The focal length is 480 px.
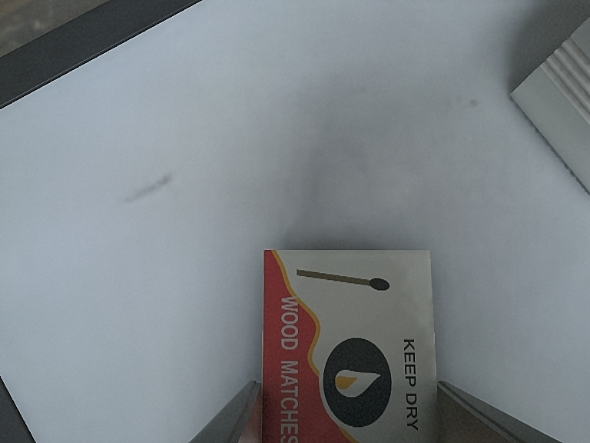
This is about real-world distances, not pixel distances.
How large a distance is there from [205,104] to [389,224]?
0.199ft

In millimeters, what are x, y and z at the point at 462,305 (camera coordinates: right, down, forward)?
(44, 22, 125)

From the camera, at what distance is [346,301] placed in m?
0.099

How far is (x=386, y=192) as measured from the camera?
0.130 meters

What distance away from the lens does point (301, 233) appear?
0.417ft

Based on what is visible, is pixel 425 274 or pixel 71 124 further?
pixel 71 124

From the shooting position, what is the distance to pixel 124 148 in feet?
0.425

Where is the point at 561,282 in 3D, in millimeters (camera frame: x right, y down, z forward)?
(71, 16, 128)

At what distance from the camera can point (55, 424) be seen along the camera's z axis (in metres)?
0.115

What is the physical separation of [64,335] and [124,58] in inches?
3.02

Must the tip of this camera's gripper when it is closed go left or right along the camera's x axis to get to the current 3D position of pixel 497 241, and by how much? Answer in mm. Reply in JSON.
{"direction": "right", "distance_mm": 45}

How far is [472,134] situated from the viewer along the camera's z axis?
135mm

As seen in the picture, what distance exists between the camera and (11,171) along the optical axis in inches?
4.99

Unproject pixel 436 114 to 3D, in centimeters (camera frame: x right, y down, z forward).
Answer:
(4.0, -3.1, 13.6)

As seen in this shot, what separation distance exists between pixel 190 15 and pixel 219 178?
0.050 metres

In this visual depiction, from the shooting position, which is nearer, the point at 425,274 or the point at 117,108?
the point at 425,274

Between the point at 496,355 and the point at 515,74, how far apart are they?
8.0 centimetres

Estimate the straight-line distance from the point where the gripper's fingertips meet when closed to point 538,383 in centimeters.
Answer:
5.6

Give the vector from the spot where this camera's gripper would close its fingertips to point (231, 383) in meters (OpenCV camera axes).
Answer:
(-0.026, 0.003, 0.015)

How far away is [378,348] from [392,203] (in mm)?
46

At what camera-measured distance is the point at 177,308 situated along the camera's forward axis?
12.2 cm

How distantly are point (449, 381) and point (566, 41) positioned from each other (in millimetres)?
86

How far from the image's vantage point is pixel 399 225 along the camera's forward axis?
129mm

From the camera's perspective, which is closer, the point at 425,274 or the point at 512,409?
the point at 425,274
